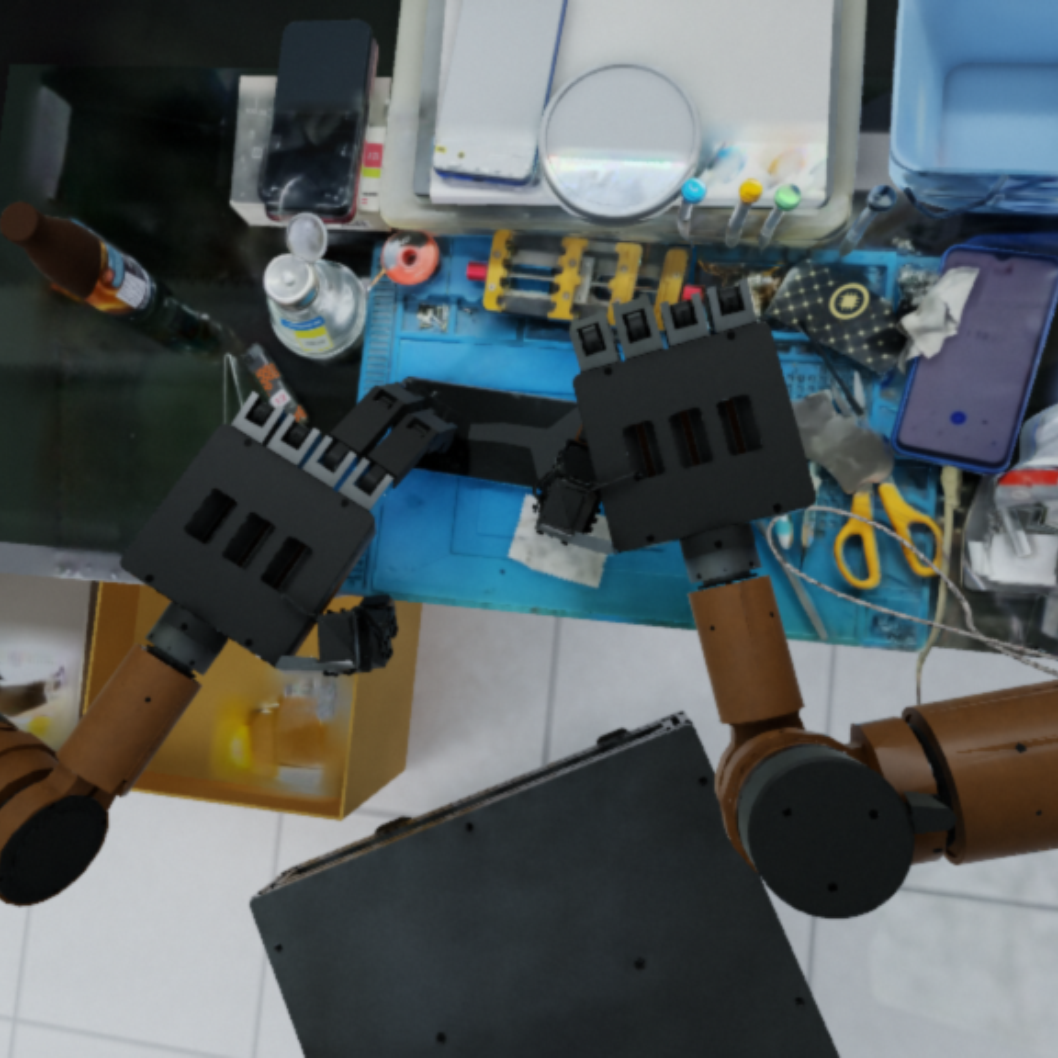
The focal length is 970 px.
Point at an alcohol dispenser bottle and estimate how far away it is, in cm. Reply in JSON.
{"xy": [327, 315], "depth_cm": 75.6}
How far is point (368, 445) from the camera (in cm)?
66.8
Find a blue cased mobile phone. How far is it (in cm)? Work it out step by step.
Location: (985, 406)
Opposite edges: (947, 464), (1007, 250)
Size in the image = √((1007 − 947)² + (464 − 250)²) = 222 px
True size ≈ 16.2 cm
Distance = focal length × true size / size in the image = 970 × 16.2 / 222 = 70.8 cm
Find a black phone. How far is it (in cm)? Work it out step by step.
Location: (302, 136)
Opposite edges: (272, 110), (361, 121)
Size in the image = √((361 − 272)² + (121 − 110)²) = 90 px
True size ≈ 7.4 cm
Distance = focal length × true size / size in the image = 970 × 7.4 / 90 = 79.8 cm
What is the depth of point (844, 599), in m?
0.73
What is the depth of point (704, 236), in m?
0.72
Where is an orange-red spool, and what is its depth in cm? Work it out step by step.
Location: (410, 259)
Opposite edges: (380, 259), (442, 259)
Size in the image = 442 − 380 = 62 px
True size ≈ 5.0 cm
Distance = focal length × true size / size in the image = 970 × 5.0 / 62 = 78.2 cm
